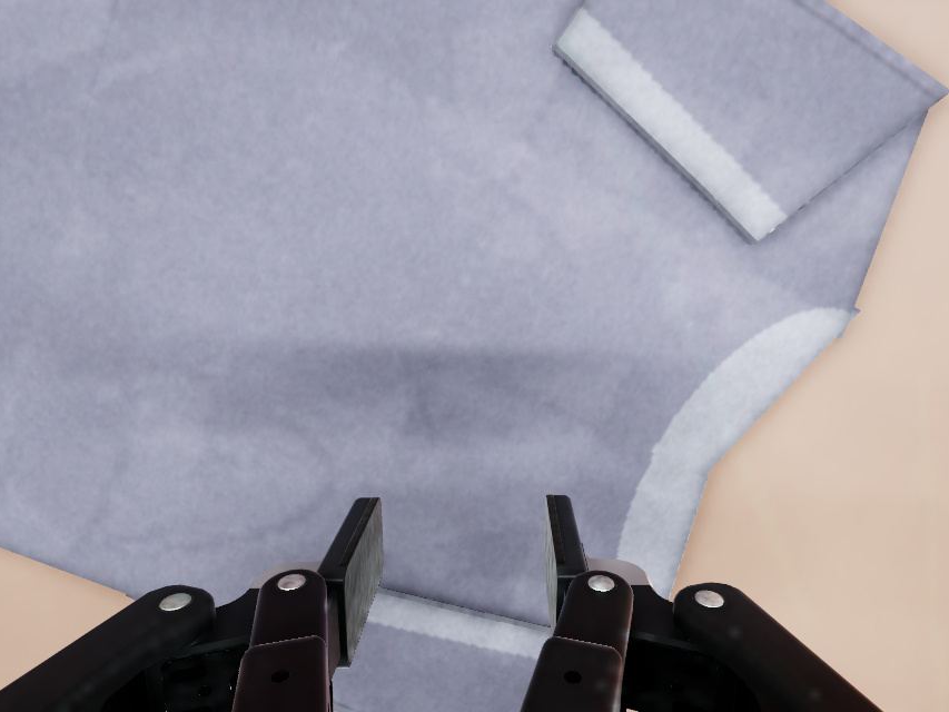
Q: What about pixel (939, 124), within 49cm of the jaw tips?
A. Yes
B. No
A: A. Yes
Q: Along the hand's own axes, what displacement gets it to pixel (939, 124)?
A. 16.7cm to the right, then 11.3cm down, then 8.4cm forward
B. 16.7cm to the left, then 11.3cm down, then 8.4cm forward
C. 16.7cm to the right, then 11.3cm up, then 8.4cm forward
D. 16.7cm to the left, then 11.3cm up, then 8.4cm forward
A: C. 16.7cm to the right, then 11.3cm up, then 8.4cm forward
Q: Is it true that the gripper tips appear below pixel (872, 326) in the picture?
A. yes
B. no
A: A. yes
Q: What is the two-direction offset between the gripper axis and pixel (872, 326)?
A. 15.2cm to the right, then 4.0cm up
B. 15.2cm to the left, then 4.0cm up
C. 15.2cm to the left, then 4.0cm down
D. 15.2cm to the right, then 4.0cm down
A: A. 15.2cm to the right, then 4.0cm up
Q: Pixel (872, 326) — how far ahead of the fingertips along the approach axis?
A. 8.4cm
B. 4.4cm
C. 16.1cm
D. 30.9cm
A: A. 8.4cm
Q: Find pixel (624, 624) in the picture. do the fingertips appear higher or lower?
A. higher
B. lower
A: A. higher
